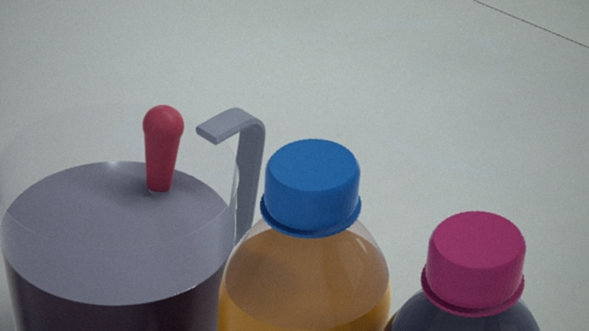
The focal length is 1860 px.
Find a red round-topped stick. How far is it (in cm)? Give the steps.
Location: (159, 133)
Endpoints: (163, 105), (163, 194)
Apparent size = 194 - 105 = 89 px
Actual size ~ 3.8 cm
Distance from the camera = focal length * actual size / apparent size = 1860 * 3.8 / 89 = 79.4 cm
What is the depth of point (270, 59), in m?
0.975
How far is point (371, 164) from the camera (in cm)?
90.4
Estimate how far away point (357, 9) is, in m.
1.019
